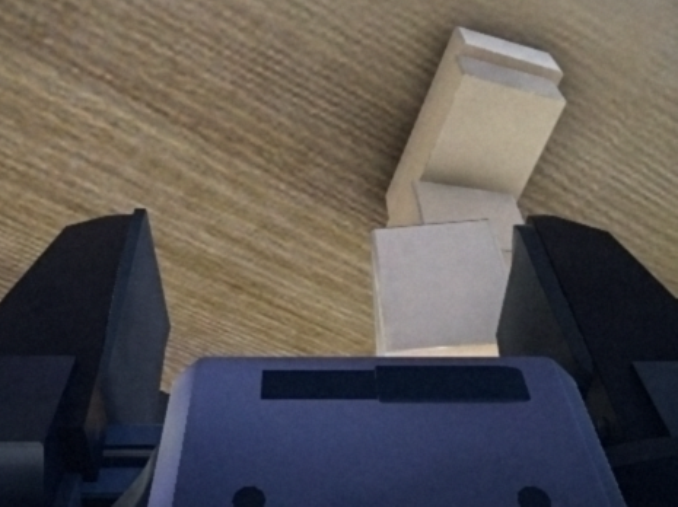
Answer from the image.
Question: Tell me whether the flat block @ x=489, y=117 is left or right of the end effector.
Answer: right

Question: Tell me whether the point at x=359, y=18 is left or right of the end effector.
Answer: right

Question: Tell me whether the point at x=458, y=286 is left or right of the end effector.
Answer: right

Question: Does the point at x=337, y=160 lie closer than 30 centimetres to the tips of the claw? True or false?
Answer: true

Question: How much more must the gripper move forward for its fingers to be level with the flat block @ x=489, y=117? Don't use digits.
Answer: nine centimetres

Question: The point at x=458, y=286 — how far ahead of the fingertips along the approach axis? Don't use digits.
Answer: three centimetres

